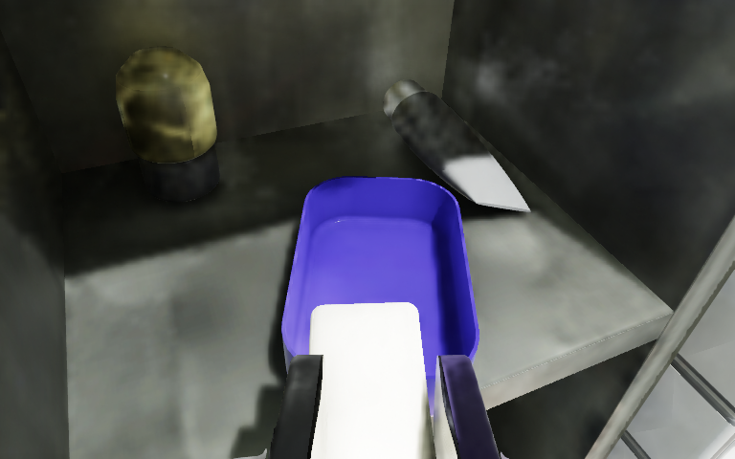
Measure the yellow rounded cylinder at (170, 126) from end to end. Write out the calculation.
Actual size ≈ 7.4 cm
Opposite edges: (151, 46), (189, 200)
Size in pixels = √((189 - 151)² + (200 - 46)²) = 159 px
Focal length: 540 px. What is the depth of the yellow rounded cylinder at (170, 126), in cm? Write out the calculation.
Depth = focal length · actual size / size in pixels = 540 · 7.4 / 159 = 25.1 cm
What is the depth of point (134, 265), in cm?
24.1
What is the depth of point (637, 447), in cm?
31.0
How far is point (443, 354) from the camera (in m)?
0.207
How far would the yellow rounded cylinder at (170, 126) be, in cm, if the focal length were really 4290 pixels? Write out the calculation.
Depth = focal length · actual size / size in pixels = 4290 · 7.4 / 159 = 199.7 cm
